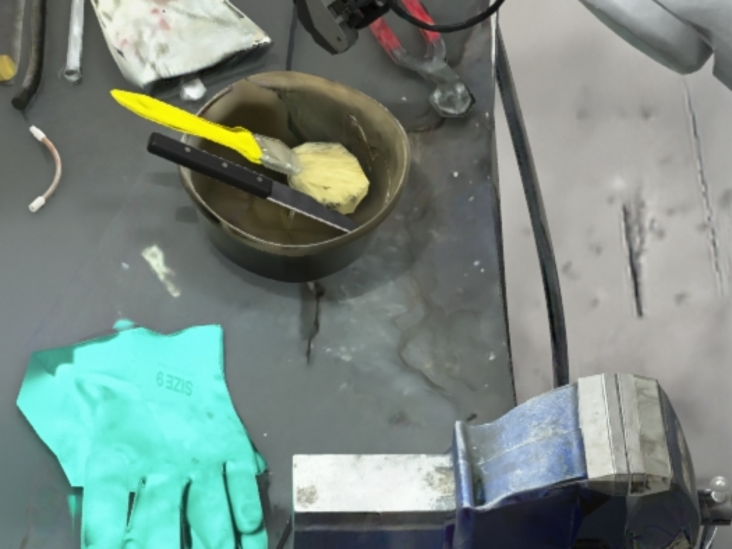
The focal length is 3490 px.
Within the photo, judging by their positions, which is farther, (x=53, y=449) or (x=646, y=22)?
(x=53, y=449)

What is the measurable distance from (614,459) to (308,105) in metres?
0.52

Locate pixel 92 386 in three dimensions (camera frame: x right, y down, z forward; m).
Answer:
(-0.203, 0.083, 2.592)

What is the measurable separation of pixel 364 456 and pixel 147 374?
23.4 centimetres

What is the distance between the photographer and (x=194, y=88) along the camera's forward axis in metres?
2.83

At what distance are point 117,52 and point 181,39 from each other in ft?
0.18

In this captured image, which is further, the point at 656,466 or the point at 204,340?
the point at 204,340

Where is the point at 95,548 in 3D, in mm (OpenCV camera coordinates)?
(-191, 194, 2470)

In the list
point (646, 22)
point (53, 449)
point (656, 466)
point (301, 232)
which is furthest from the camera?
point (301, 232)

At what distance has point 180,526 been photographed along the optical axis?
2.50 meters

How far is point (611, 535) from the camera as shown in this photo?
8.000ft

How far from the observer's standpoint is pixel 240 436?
2564 mm

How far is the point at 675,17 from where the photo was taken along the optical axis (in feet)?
7.35

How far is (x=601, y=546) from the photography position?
2446mm

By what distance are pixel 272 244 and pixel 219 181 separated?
0.14 metres

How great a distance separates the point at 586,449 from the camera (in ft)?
7.82

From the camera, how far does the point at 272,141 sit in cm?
272.8
